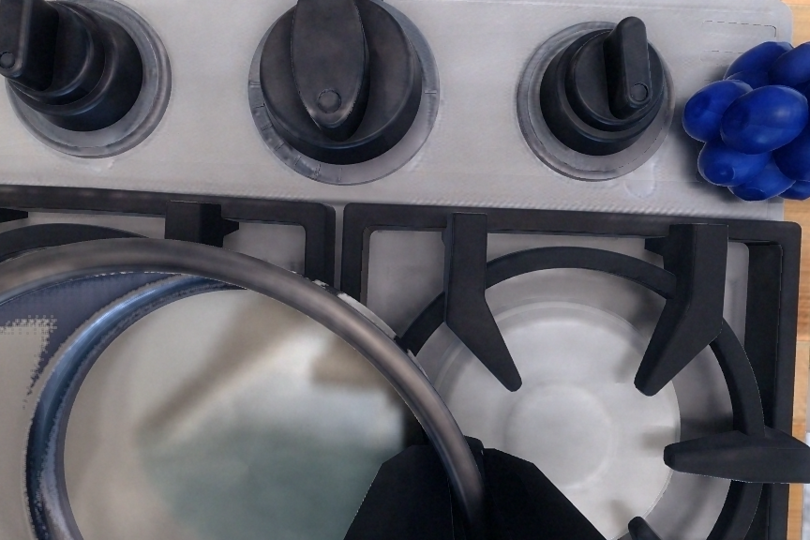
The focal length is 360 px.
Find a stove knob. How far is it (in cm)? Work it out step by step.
Position in the image: (96, 66)
Endpoints: (62, 128), (75, 3)
Apparent size = sqrt((75 - 62)^2 + (128 - 3)^2) = 126 px
Real size ≈ 3.5 cm
Depth = focal length * real size / apparent size = 360 * 3.5 / 126 = 10.0 cm
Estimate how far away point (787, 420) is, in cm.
10.5
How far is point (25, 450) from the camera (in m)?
0.073
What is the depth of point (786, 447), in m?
0.096
